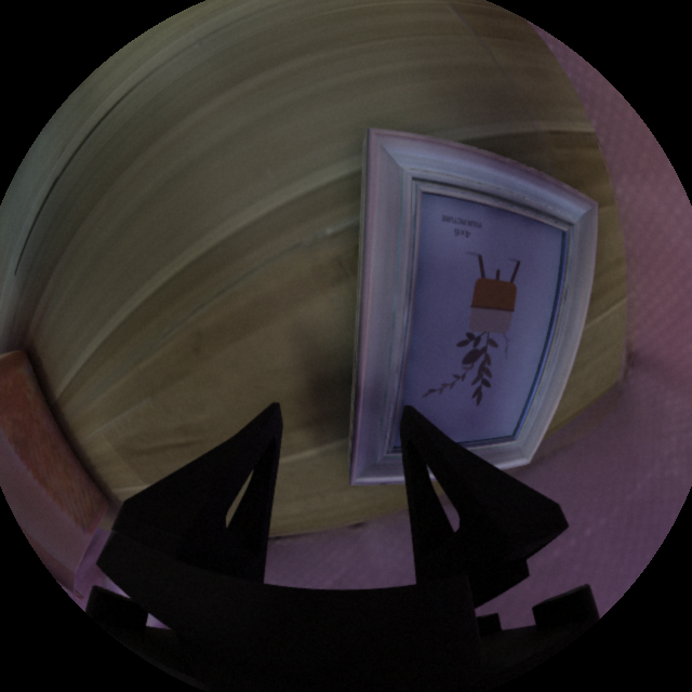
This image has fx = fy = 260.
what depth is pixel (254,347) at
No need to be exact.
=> 0.14 metres
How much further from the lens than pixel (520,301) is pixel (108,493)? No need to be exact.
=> 0.09 metres
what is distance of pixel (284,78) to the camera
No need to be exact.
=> 0.08 metres
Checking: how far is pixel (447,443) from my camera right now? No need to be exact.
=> 0.07 metres
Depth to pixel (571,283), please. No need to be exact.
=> 0.11 metres
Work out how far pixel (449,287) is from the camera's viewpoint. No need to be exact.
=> 0.11 metres
